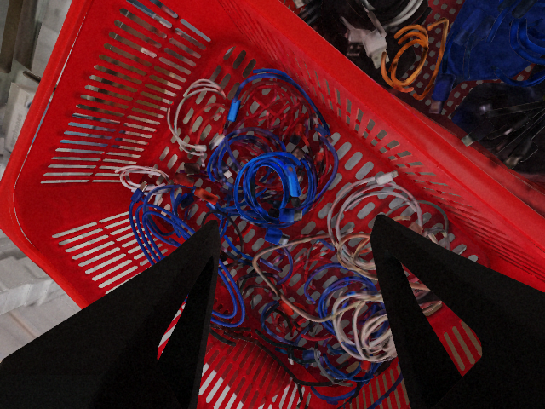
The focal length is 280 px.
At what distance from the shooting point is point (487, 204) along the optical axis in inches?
5.39

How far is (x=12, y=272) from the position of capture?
1.482 feet

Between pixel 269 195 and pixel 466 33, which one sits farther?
pixel 269 195

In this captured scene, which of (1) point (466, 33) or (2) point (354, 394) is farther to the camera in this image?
(2) point (354, 394)

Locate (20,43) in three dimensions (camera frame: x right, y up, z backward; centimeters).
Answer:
(-34.7, 22.2, -38.5)

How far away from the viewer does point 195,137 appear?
32.4cm

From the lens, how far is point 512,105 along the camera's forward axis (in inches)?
6.43

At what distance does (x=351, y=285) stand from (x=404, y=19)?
0.242 m

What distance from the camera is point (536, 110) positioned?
156mm

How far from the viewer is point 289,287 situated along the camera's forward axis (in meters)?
0.322

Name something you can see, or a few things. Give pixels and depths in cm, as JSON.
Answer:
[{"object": "red basket", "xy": [513, 219], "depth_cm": 13.4}, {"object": "blue coil", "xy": [524, 3], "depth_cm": 14.9}, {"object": "blue cable", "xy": [292, 179], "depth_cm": 23.4}, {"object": "orange cable", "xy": [393, 66], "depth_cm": 19.9}]

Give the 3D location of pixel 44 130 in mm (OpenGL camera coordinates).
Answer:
(-186, 60, -228)

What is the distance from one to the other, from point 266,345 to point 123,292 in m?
0.302

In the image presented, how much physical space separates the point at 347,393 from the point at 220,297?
173mm

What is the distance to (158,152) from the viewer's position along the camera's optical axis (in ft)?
1.121

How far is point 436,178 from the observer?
165 mm

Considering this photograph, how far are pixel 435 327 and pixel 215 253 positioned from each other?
0.267m

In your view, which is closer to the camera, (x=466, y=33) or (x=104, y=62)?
(x=466, y=33)
